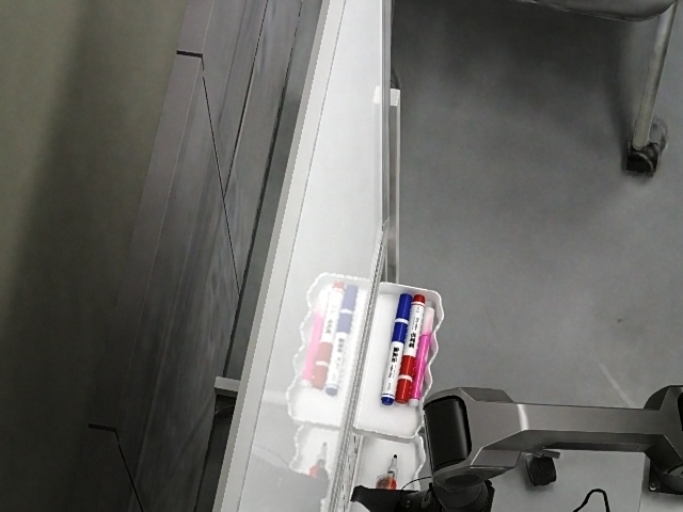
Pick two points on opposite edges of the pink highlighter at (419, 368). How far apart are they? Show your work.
Actual size: about 13.2 cm
Opposite edges: (413, 407), (429, 307)
Size in pixels = sqrt((429 - 413)^2 + (407 - 307)^2) = 101 px
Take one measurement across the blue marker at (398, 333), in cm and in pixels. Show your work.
Actual size: about 14.8 cm
Opposite edges: (386, 405), (406, 293)
Size in pixels = sqrt((406 - 386)^2 + (405 - 293)^2) = 114 px
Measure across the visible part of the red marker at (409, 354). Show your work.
Actual size: about 14.5 cm
Opposite edges: (400, 404), (420, 294)
Size in pixels = sqrt((420 - 400)^2 + (404 - 294)^2) = 112 px
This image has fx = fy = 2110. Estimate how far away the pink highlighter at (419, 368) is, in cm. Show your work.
Depth = focal length * actual size / size in pixels = 2110 * 13.2 / 101 = 275.8 cm
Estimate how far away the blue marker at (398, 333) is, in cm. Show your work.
Depth = focal length * actual size / size in pixels = 2110 * 14.8 / 114 = 273.9 cm
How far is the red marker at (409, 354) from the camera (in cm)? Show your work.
Depth = focal length * actual size / size in pixels = 2110 * 14.5 / 112 = 273.2 cm
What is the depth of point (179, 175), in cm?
260.3
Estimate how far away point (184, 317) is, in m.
2.82
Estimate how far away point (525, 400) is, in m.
3.29
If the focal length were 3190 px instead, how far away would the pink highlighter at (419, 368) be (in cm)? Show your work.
Depth = focal length * actual size / size in pixels = 3190 * 13.2 / 101 = 416.9 cm
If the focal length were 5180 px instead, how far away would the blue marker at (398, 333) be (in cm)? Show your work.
Depth = focal length * actual size / size in pixels = 5180 * 14.8 / 114 = 672.5 cm
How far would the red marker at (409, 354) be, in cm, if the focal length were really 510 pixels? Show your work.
Depth = focal length * actual size / size in pixels = 510 * 14.5 / 112 = 66.0 cm
